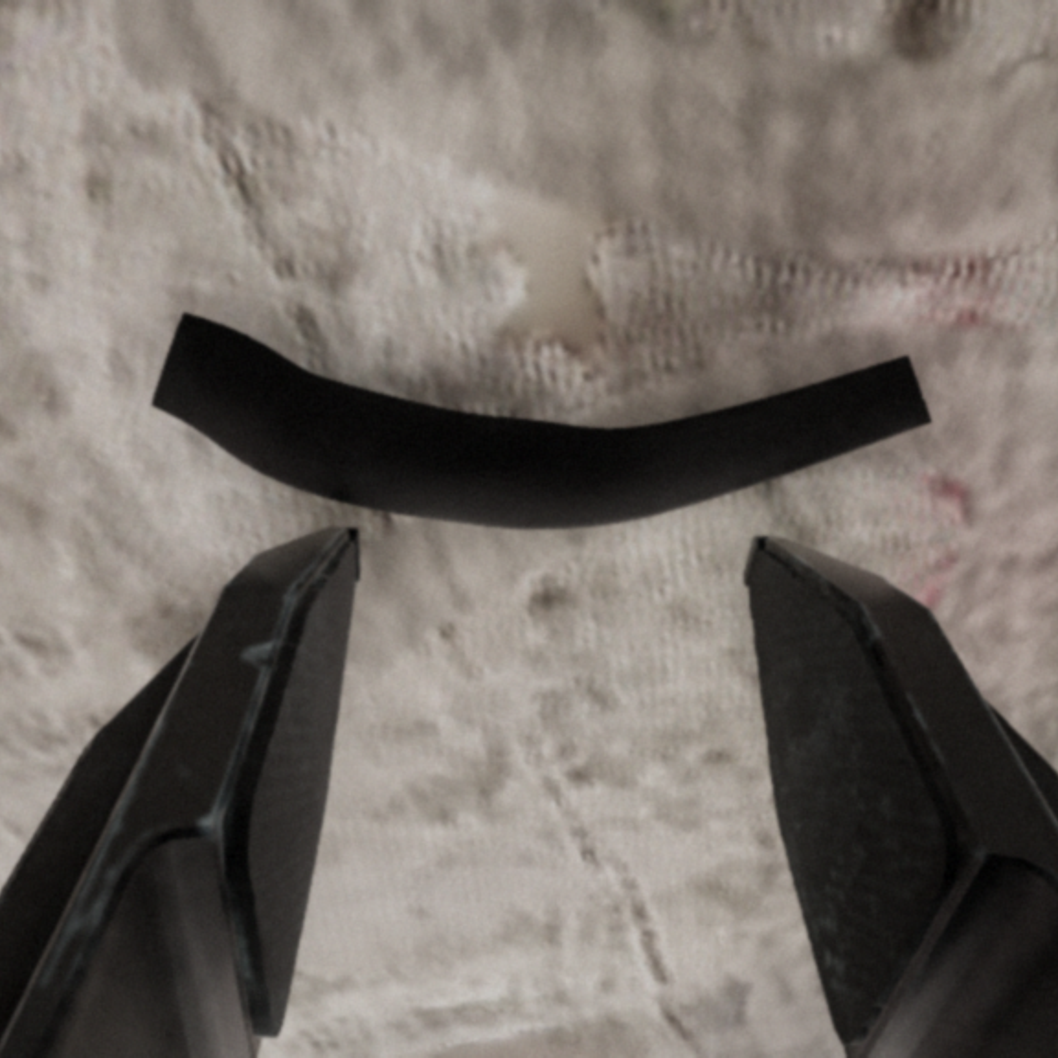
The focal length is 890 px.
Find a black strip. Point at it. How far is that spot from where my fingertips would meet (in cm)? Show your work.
Where the fingertips would meet: pixel (552, 541), depth ≈ 10.6 cm
Black strip: pixel (684, 469), depth ≈ 9.8 cm
Ahead = object depth - fingertip depth = 9.8 - 10.6 = -0.8 cm
Right of the fingertips ≈ 1.4 cm
Down from the fingertips ≈ -0.8 cm
Distance = √(ahead² + right² + down²) = √((-0.8)² + 1.4² + (-0.8)²) = 1.8 cm
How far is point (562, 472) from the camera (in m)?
0.099
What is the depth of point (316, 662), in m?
0.079
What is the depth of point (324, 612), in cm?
8.1
